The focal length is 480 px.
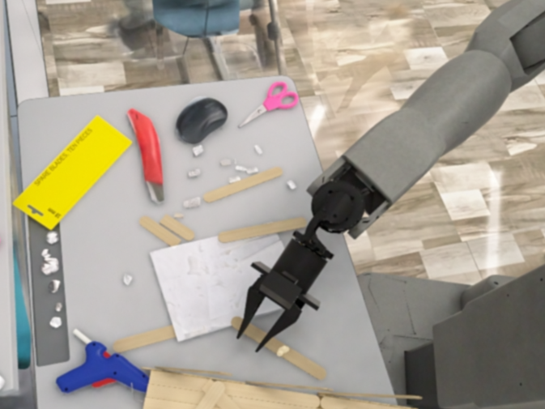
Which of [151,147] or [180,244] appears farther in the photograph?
[151,147]

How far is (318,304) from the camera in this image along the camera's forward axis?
62.1 cm

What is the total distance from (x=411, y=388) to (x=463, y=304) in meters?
0.265

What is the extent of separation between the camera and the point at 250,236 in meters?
0.784

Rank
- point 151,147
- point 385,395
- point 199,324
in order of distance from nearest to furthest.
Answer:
point 385,395, point 199,324, point 151,147

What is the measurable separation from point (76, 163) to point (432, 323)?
89.9 cm

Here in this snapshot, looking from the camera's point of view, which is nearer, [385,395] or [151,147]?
[385,395]

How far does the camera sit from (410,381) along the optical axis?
108.8 cm

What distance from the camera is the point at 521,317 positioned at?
745 millimetres

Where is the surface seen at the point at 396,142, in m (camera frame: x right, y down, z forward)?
(0.158, -0.078, 0.644)

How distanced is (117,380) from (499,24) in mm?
748

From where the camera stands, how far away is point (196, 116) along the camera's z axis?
0.844m

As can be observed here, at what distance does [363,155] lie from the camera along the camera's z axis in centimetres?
63.6

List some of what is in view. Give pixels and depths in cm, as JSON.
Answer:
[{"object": "wooden popsicle stick structure", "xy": [316, 408], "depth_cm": 67.0}, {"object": "red utility knife", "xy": [147, 141], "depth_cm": 81.9}, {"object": "yellow blade packet", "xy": [96, 138], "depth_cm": 82.1}, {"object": "blue hot glue gun", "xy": [101, 363], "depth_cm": 63.4}]

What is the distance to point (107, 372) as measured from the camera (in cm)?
63.1

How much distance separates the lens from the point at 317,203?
0.618 metres

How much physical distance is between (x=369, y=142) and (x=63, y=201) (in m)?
0.483

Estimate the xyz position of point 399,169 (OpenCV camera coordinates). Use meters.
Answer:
(0.160, -0.043, 0.633)
